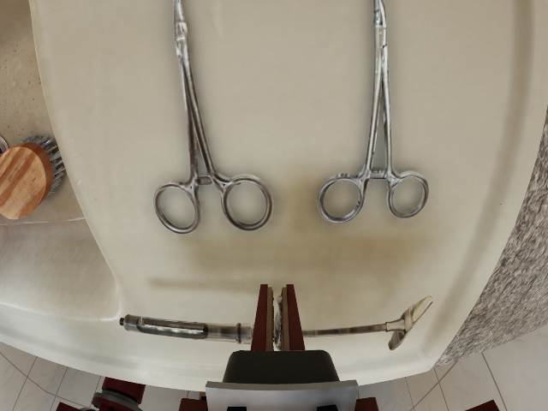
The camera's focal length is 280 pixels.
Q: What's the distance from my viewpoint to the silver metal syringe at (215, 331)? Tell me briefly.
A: Depth: 5.4 inches.
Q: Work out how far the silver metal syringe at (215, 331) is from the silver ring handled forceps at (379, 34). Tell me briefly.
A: Roughly 6.5 inches in a straight line.
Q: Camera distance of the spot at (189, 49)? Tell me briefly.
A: Close to 4.1 inches.
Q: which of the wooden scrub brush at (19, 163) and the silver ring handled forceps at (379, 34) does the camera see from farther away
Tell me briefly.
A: The wooden scrub brush, by depth.
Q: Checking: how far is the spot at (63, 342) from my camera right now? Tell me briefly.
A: Approximately 9.7 inches.
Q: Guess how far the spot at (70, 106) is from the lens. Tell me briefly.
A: About 4.5 inches from the camera.
